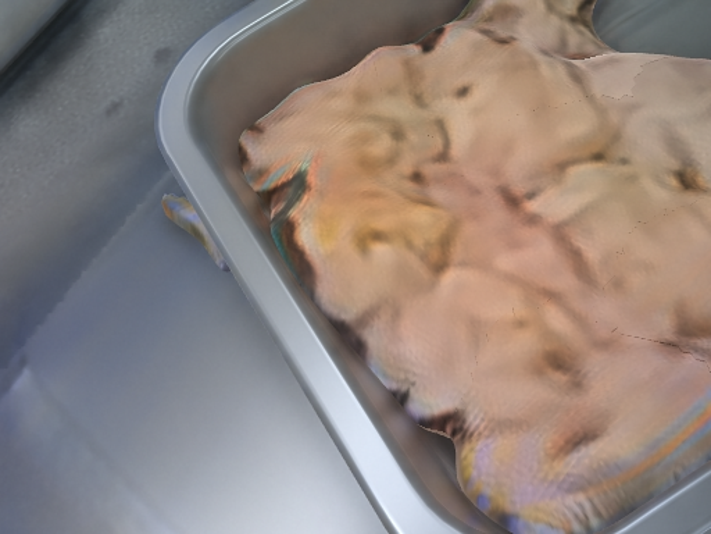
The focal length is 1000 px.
> I need to know: is the spot at pixel <517, 449> over 0.3 m from the camera?
No.
> I need to know: is the spot at pixel <243, 146> over 0.2 m from the camera?
Yes.
> I need to know: is the spot at pixel <93, 524> over 0.4 m from the camera?
No.
> I need to know: is the spot at pixel <221, 438> over 0.6 m from the camera?
No.
> I need to know: is the spot at pixel <167, 320> over 0.65 m from the camera?
No.
> I need to know: is the spot at pixel <132, 529> over 0.38 m from the camera?
No.
